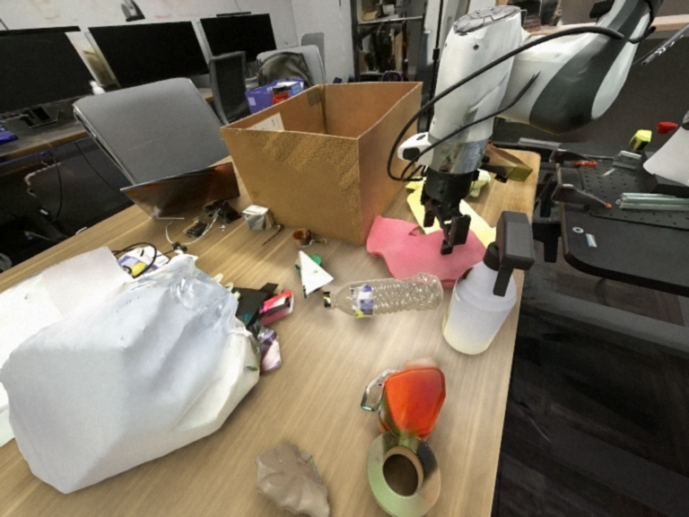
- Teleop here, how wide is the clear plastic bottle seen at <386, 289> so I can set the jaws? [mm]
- ~63 mm
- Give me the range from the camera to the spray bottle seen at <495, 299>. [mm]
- ~319 mm
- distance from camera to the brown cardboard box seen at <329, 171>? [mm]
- ~527 mm
